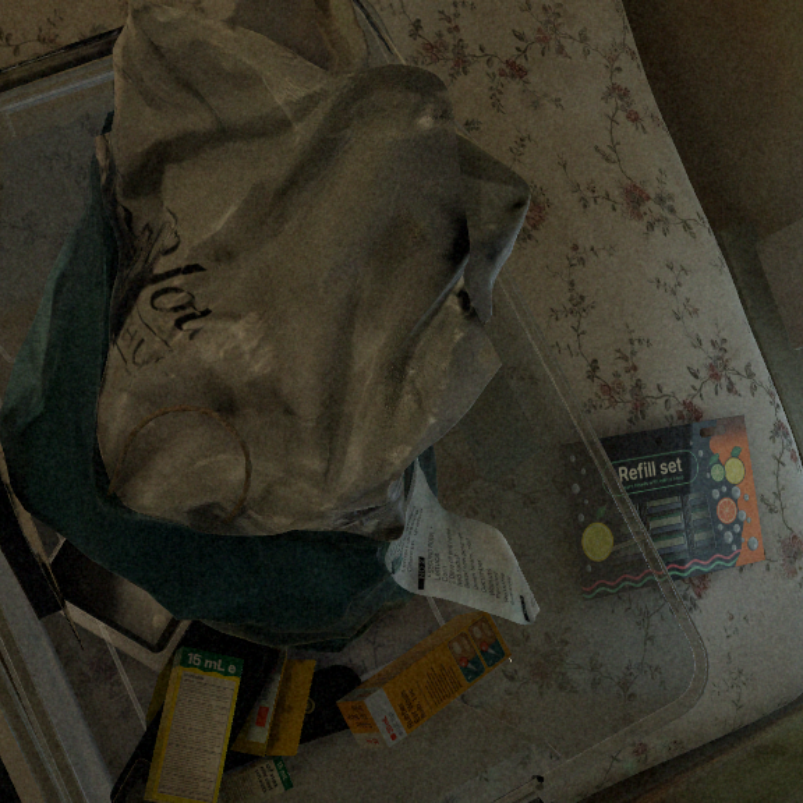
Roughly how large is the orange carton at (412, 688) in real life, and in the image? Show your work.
Physical size ≈ 14.0 cm
Endpoints: (351, 733), (497, 628)
Apparent size = √((497 − 351)² + (733 − 628)²) = 180 px
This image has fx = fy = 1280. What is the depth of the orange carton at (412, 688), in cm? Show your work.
Distance from the camera = focal length × physical size / apparent size = 1280 × 14.0 / 180 = 99.6 cm
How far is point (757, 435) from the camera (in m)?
1.178
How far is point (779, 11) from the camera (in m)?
1.391
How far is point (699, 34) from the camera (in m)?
1.529
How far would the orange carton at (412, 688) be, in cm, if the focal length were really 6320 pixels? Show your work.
Distance from the camera = focal length × physical size / apparent size = 6320 × 14.0 / 180 = 491.6 cm
